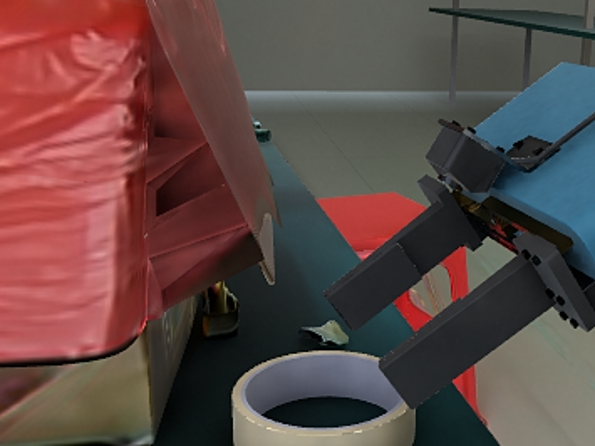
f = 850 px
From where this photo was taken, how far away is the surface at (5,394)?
around 407 mm
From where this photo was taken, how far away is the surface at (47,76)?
around 344 mm
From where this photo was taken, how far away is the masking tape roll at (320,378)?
around 454 mm
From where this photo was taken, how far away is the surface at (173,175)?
around 370 mm
